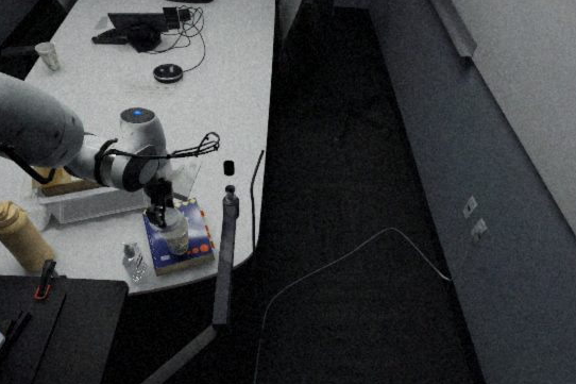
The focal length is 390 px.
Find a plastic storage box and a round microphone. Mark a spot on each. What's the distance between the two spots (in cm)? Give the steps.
Plastic storage box: at (69, 209), depth: about 126.1 cm
Round microphone: at (168, 76), depth: about 182.3 cm
Gap across the image: about 65.5 cm
Depth gap = 182.3 - 126.1 = 56.2 cm
Distance = sqrt(gap across the image^2 + depth gap^2) = sqrt(65.5^2 + 56.2^2) = 86.3 cm
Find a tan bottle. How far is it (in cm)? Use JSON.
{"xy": [15, 238], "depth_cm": 105.8}
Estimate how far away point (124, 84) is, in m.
1.813
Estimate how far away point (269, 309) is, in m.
1.950
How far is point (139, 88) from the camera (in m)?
1.799
